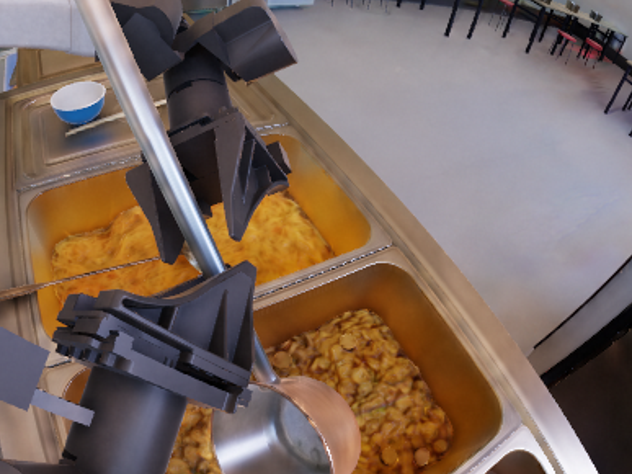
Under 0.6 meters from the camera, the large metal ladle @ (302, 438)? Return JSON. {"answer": true}
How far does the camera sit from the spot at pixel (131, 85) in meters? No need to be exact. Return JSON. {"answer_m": 0.21}
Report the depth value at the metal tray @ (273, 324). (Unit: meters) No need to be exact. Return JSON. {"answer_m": 0.57}
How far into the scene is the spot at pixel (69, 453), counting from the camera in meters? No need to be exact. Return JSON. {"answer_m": 0.16}
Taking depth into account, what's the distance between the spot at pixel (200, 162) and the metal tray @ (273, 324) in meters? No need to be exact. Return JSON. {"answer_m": 0.33}
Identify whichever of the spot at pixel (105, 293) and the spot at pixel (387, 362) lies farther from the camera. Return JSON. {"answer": "spot at pixel (387, 362)"}
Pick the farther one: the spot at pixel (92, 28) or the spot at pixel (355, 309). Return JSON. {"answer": "spot at pixel (355, 309)"}
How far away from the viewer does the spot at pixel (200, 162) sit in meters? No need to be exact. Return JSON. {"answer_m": 0.30}
